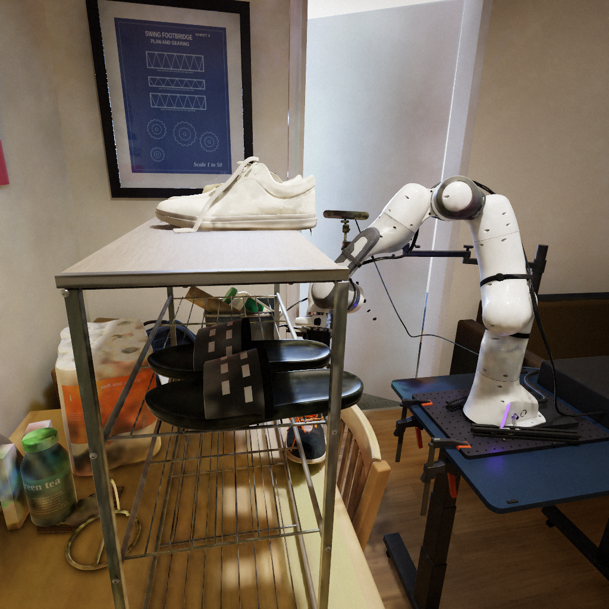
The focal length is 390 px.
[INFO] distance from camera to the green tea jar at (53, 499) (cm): 81.9
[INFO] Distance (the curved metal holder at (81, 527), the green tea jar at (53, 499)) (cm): 8.2
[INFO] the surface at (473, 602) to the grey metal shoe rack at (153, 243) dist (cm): 171.1
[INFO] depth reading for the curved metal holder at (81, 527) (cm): 81.8
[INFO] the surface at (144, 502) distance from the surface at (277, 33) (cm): 185.0
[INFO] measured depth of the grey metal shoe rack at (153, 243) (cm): 57.6
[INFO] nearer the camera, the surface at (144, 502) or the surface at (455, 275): surface at (144, 502)
